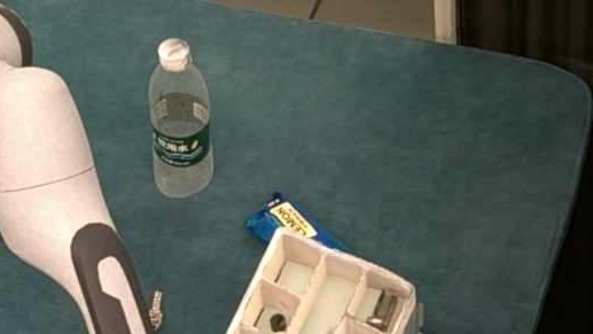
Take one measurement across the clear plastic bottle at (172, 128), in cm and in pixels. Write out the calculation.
Real size ≈ 6.4 cm
Edges: (151, 130), (209, 126)
Size in pixels = √((209 - 151)² + (130 - 126)²) = 58 px
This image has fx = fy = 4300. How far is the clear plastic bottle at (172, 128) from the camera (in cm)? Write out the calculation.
Depth = focal length × real size / size in pixels = 4300 × 6.4 / 58 = 474.5 cm
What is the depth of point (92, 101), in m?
4.85
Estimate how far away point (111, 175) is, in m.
4.80
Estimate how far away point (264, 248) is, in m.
4.72
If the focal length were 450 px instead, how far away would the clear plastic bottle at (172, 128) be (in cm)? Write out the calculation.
Depth = focal length × real size / size in pixels = 450 × 6.4 / 58 = 49.7 cm
